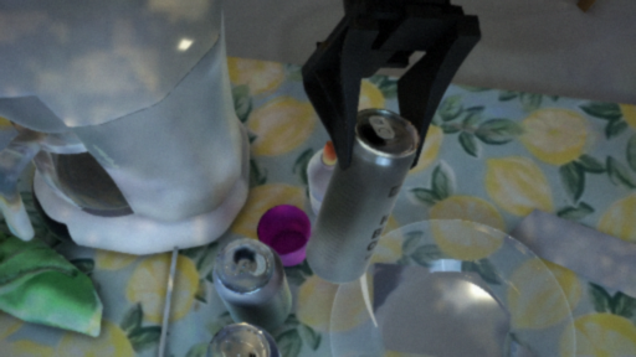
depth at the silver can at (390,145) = 24.3 in.
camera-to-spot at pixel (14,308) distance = 33.4 in.
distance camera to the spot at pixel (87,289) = 33.4 in.
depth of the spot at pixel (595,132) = 35.7 in.
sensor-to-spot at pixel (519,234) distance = 33.7 in.
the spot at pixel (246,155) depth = 35.1 in.
